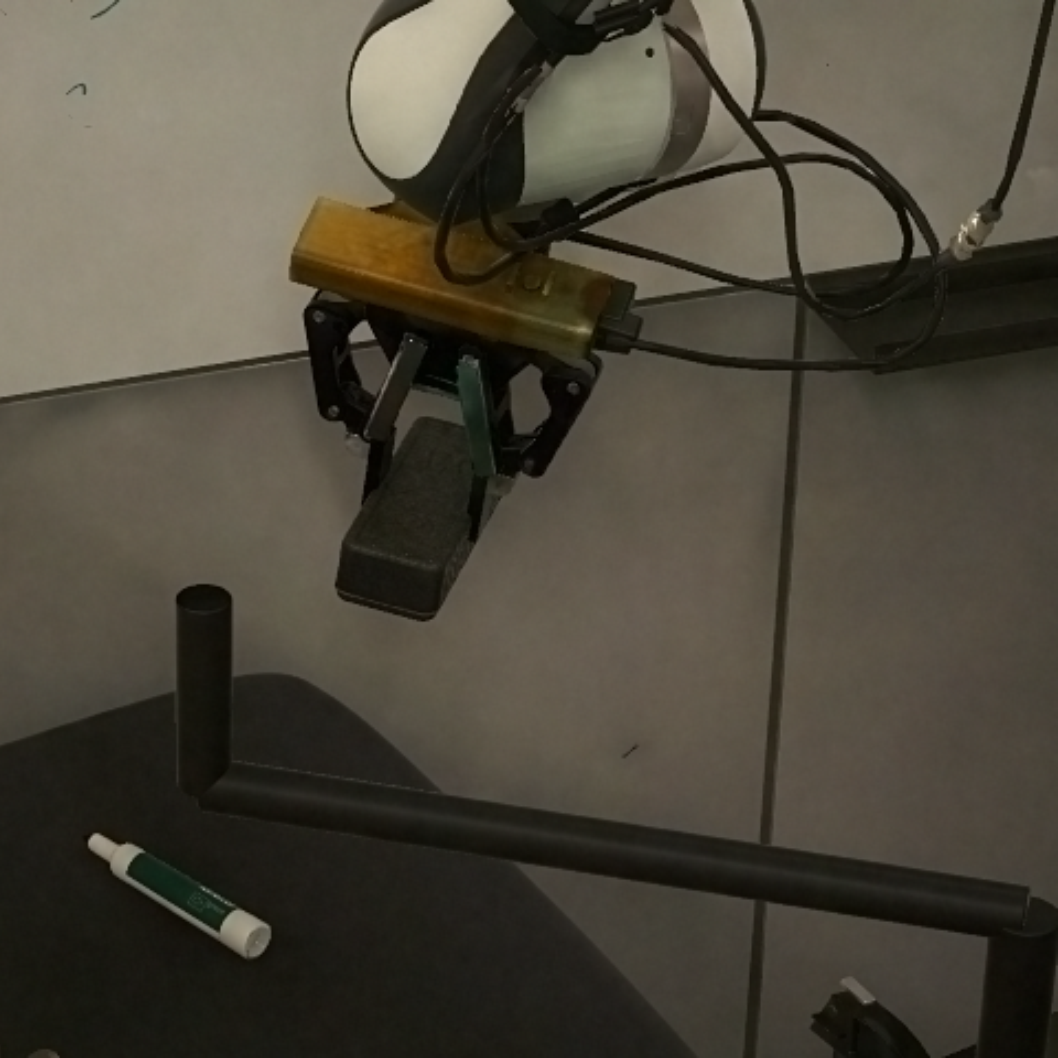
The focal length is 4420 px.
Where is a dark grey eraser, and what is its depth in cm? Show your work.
Position in the image: (389, 552)
Edge pixels: (370, 494), (471, 550)
Span in the image = sqrt((471 - 370)**2 + (550 - 494)**2) = 115 px
Actual span ~ 5.5 cm
Depth = focal length * actual span / span in the image = 4420 * 5.5 / 115 = 211.4 cm
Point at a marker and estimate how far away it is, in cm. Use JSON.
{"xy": [221, 924], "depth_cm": 204.8}
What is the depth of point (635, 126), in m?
1.823
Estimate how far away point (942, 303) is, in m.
1.926
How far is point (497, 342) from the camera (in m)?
2.010
